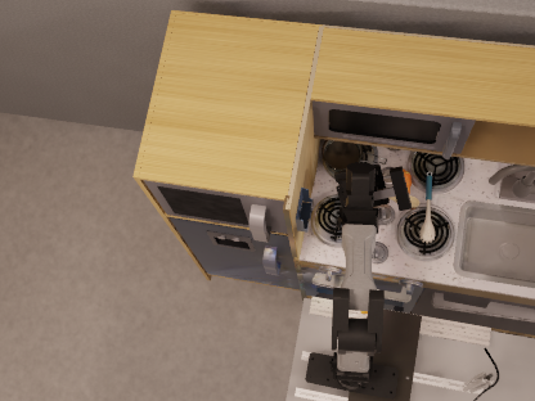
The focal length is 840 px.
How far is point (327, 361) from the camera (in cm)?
191.2
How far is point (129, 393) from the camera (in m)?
2.637
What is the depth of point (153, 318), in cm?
268.5
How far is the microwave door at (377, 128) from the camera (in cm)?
168.5
